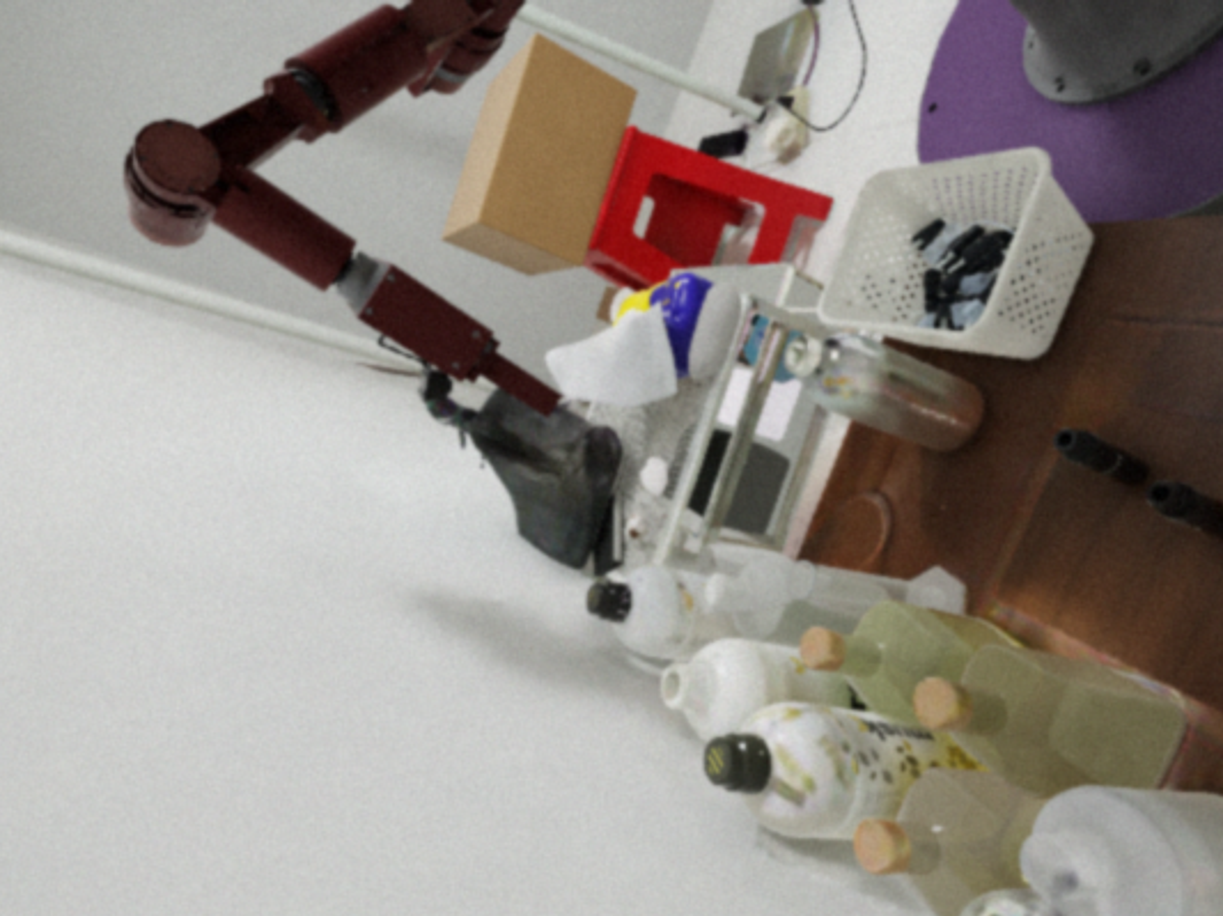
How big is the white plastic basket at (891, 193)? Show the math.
Physical span ≈ 20.8 cm
Edge pixels: (849, 219), (1082, 268)
Apparent span = √((1082 - 849)² + (268 - 219)²) = 238 px
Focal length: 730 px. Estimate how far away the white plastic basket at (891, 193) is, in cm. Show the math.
Depth = focal length · physical span / apparent span = 730 · 20.8 / 238 = 63.8 cm
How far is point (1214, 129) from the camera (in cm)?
63.9
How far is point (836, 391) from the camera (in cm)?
59.4
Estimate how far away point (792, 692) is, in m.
0.550
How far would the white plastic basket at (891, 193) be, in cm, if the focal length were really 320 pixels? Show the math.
Depth = focal length · physical span / apparent span = 320 · 20.8 / 238 = 28.0 cm
